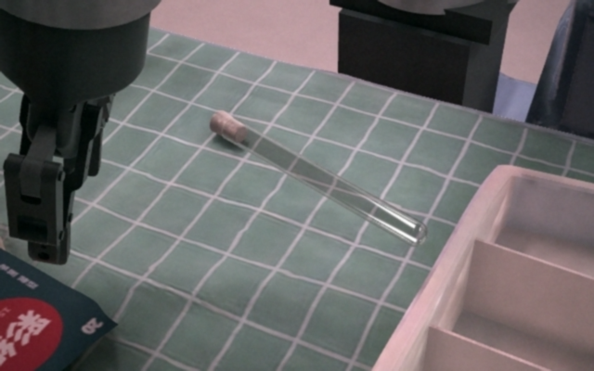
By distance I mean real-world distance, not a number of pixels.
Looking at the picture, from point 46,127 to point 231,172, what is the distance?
269 mm

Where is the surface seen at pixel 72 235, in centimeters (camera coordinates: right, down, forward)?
(-16.5, 3.7, 60.5)

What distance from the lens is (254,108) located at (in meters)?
0.720

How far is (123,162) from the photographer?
2.199 feet

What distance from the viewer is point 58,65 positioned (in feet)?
1.226

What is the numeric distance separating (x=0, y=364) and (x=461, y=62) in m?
0.507

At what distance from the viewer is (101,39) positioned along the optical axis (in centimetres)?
37.0

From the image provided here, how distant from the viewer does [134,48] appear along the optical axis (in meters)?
0.391

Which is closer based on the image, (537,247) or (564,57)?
(537,247)

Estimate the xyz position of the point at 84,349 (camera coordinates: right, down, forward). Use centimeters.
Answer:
(-13.2, 10.2, 51.1)

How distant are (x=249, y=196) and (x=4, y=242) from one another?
0.185 metres

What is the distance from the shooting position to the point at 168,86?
29.38 inches

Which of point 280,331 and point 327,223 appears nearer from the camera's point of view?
point 280,331

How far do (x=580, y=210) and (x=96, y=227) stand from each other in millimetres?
389

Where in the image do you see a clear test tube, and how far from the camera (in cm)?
(419, 236), 58.0 cm

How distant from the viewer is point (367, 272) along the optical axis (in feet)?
1.887

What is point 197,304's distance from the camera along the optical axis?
0.558 metres

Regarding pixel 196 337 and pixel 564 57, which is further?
pixel 564 57
